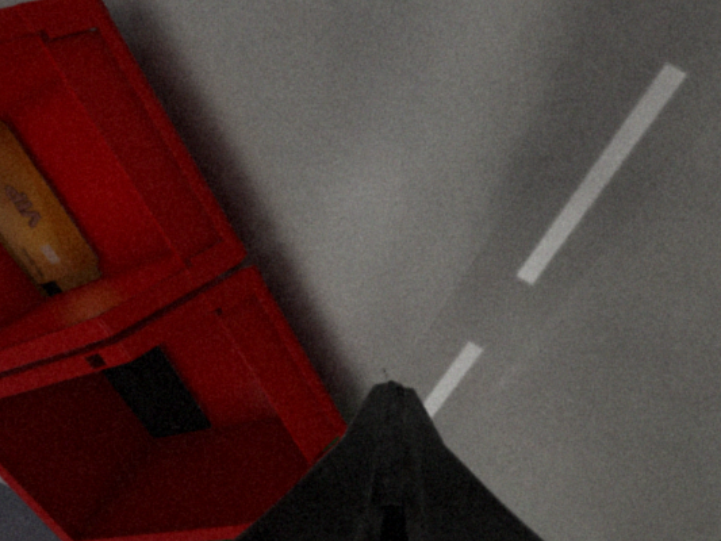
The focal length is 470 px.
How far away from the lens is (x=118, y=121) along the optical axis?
0.196 metres

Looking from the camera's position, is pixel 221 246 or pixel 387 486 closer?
pixel 387 486

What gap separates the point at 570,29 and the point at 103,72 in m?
0.181

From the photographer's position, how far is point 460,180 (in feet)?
0.682

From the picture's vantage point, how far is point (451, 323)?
0.243m

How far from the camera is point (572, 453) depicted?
0.852 feet

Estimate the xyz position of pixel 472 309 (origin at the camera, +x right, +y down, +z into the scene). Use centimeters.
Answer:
(5.9, 2.0, 23.6)

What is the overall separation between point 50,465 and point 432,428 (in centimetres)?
28.7

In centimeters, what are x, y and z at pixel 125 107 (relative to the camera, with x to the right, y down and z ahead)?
(-9.3, -6.6, 19.7)

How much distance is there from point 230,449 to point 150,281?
0.446 feet

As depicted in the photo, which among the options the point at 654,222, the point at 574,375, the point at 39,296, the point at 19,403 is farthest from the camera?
the point at 39,296

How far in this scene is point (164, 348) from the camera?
0.308 meters

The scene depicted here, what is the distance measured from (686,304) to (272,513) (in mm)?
215

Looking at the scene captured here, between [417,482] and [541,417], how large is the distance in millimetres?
212

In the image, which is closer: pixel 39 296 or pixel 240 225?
pixel 240 225

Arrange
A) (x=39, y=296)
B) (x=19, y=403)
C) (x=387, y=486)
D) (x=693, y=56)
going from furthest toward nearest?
(x=39, y=296)
(x=19, y=403)
(x=693, y=56)
(x=387, y=486)

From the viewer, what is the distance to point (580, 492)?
0.271 m

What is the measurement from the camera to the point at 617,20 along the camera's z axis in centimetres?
16.4

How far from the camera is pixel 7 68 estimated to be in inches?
7.89

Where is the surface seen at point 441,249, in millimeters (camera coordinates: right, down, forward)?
(41, -10, 226)

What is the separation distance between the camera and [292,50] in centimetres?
20.4

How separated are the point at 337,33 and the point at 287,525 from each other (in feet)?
0.619
